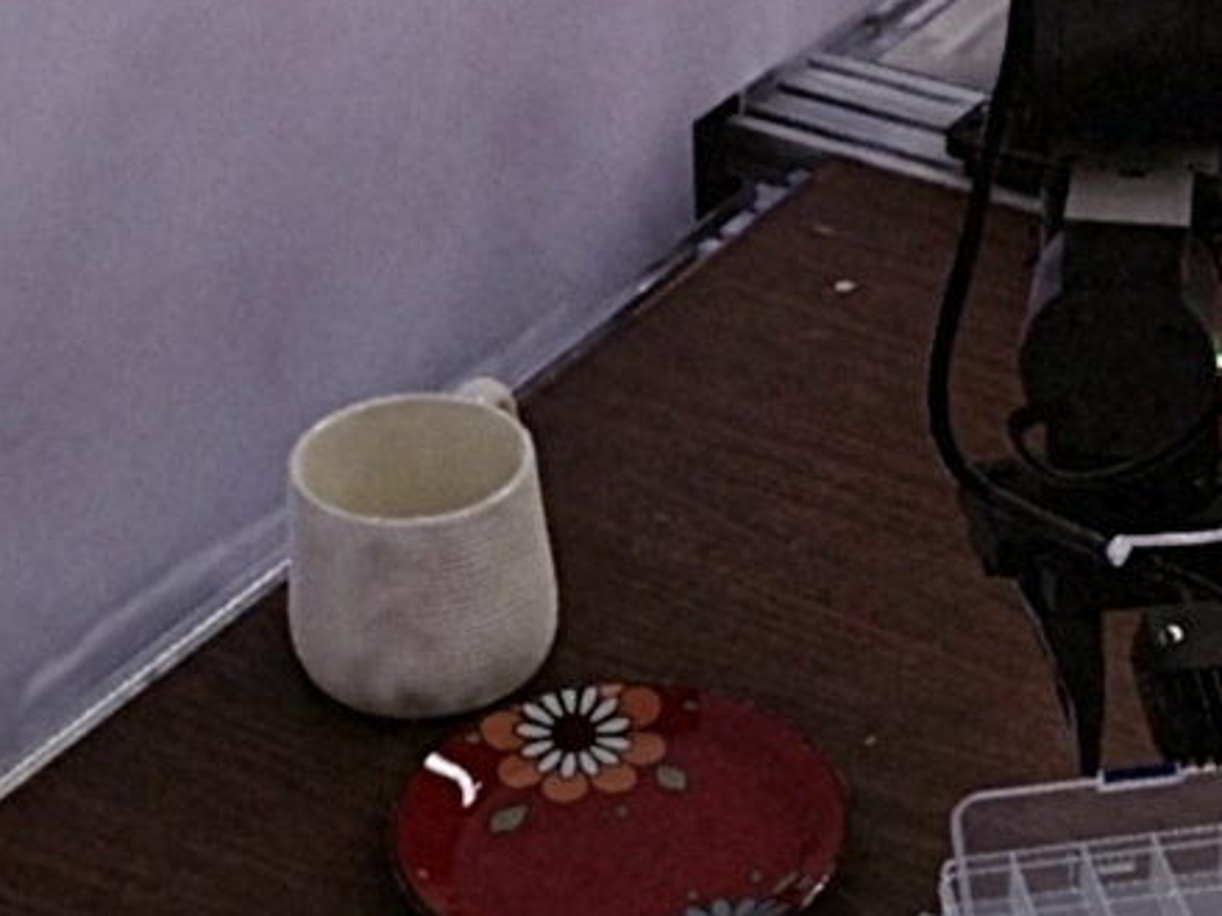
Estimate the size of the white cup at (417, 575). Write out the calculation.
Real size ≈ 12.4 cm
Edges: (388, 398), (441, 715)
Size in pixels = √((441 − 388)² + (715 − 398)²) = 321 px
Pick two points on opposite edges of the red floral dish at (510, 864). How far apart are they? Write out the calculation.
Real size ≈ 15.9 cm
Edges: (390, 829), (851, 829)
Size in pixels = 851 − 390 = 461 px
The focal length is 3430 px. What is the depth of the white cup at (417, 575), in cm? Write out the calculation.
Depth = focal length × real size / size in pixels = 3430 × 12.4 / 321 = 132.5 cm
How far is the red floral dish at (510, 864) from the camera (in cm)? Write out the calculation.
Depth = focal length × real size / size in pixels = 3430 × 15.9 / 461 = 118.3 cm
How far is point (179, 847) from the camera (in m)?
1.208
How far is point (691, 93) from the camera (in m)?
1.641
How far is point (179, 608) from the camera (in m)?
1.407
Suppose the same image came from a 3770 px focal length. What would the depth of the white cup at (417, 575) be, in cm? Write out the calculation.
Depth = focal length × real size / size in pixels = 3770 × 12.4 / 321 = 145.6 cm
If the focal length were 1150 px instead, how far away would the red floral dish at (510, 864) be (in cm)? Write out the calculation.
Depth = focal length × real size / size in pixels = 1150 × 15.9 / 461 = 39.7 cm
